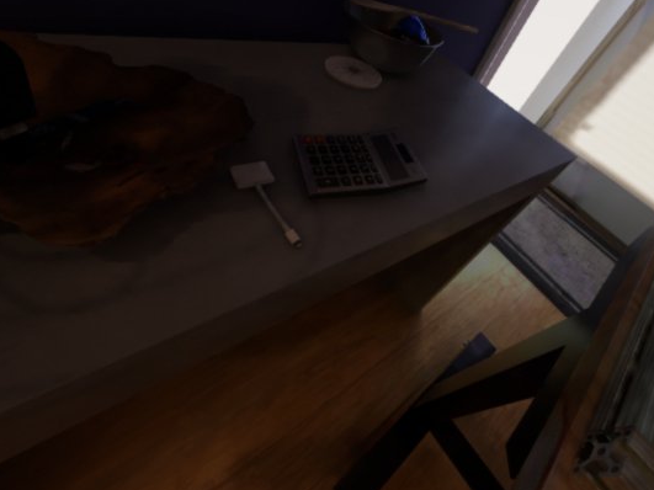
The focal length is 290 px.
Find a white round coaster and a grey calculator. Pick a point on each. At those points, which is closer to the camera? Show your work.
White round coaster: pixel (336, 67), depth ~ 51.4 cm
Grey calculator: pixel (343, 163), depth ~ 34.3 cm
Comparison: 34.3 < 51.4
Answer: grey calculator
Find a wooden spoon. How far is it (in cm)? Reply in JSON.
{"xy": [359, 1], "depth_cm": 54.9}
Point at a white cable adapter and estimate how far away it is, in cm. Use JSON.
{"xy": [248, 179], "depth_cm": 29.8}
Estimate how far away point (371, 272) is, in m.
0.363
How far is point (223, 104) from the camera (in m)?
0.313
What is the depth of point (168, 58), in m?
0.405
